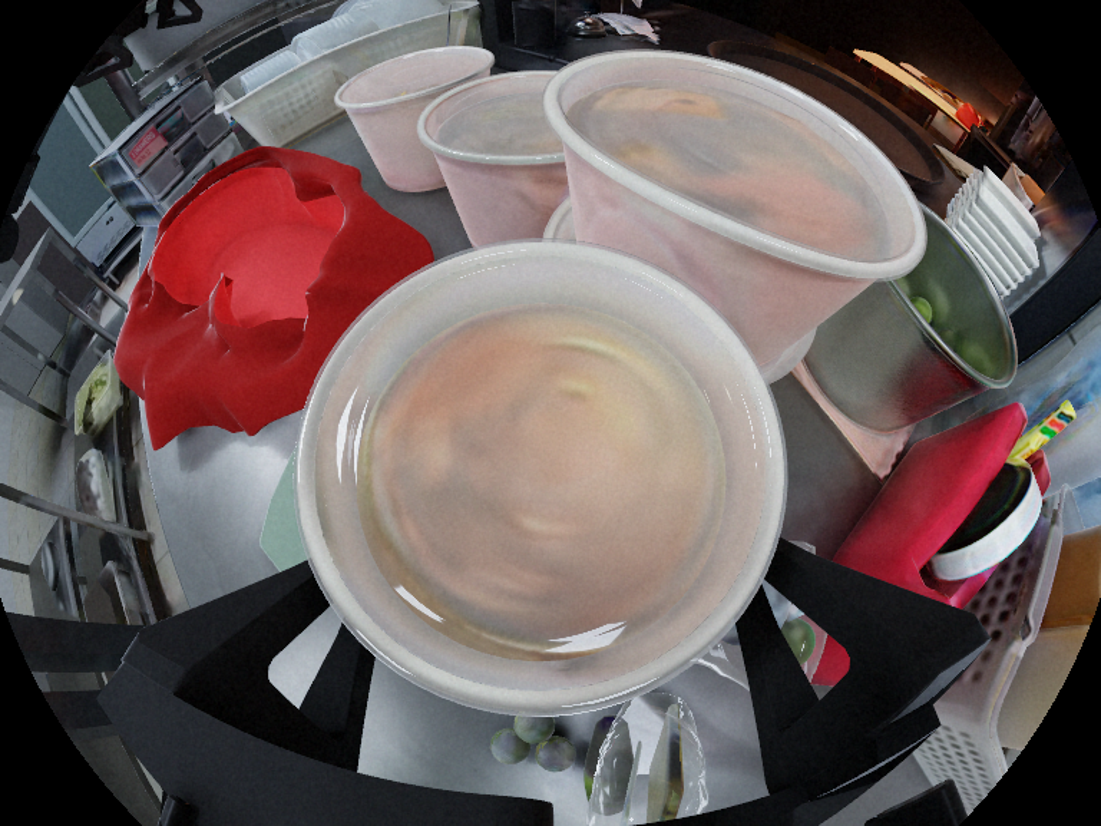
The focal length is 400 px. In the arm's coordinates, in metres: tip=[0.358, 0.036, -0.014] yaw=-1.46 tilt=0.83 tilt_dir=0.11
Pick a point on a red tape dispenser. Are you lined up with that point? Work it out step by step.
Red tape dispenser: pixel (941, 488)
Going straight down, the gripper lands at: (556, 546)
Gap right in the picture ≈ 0.218 m
Gap up in the picture ≈ 0.005 m
Picture right, in the arm's axes = (cos(yaw), sin(yaw)) = (cos(-1.46), sin(-1.46)) = (0.111, -0.994)
Picture up, in the arm's axes = (-sin(yaw), cos(yaw)) = (0.994, 0.111)
Move = gap right · picture right + gap up · picture up = 0.218 · (0.111, -0.994) + 0.005 · (0.994, 0.111) = (0.029, -0.216) m
Goal = tip + move = (0.358, 0.036) + (0.029, -0.216) = (0.387, -0.180) m
Distance to move = √(0.029² + (-0.216)²) = 0.218 m
Lined up (within 0.02 m)? 0.218 ≥ 0.02, so no
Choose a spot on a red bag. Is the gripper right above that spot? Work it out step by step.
Red bag: pixel (258, 276)
Going straight down, the gripper lands at: (556, 546)
Gap right in the picture ≈ -0.267 m
Gap up in the picture ≈ 0.219 m
Picture right, in the arm's axes = (cos(yaw), sin(yaw)) = (cos(-1.46), sin(-1.46)) = (0.111, -0.994)
Picture up, in the arm's axes = (-sin(yaw), cos(yaw)) = (0.994, 0.111)
Move = gap right · picture right + gap up · picture up = -0.267 · (0.111, -0.994) + 0.219 · (0.994, 0.111) = (0.188, 0.290) m
Goal = tip + move = (0.358, 0.036) + (0.188, 0.290) = (0.546, 0.326) m
Distance to move = √(0.188² + 0.290²) = 0.346 m
Lined up (within 0.02 m)? 0.346 ≥ 0.02, so no
